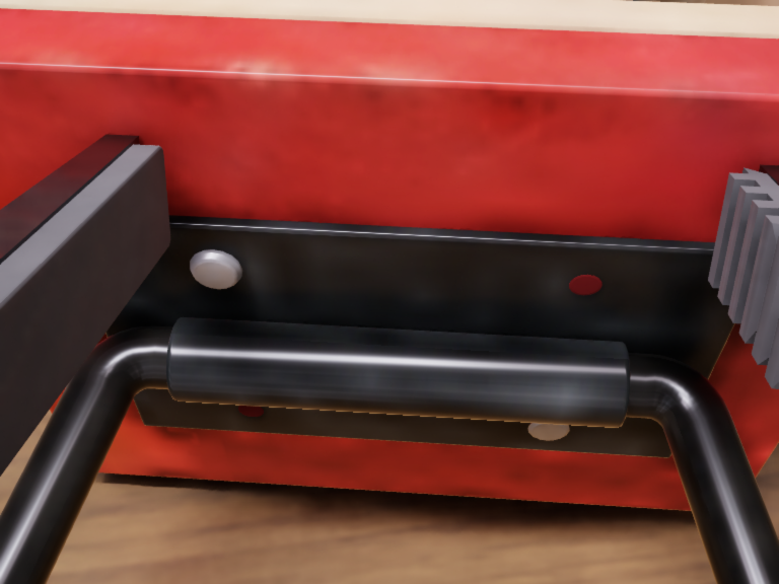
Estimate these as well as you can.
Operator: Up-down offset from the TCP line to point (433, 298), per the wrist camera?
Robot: Down by 1.6 cm.
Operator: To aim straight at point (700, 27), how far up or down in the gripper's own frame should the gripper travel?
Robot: Up by 1.8 cm.
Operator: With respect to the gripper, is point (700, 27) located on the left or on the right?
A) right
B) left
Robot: A
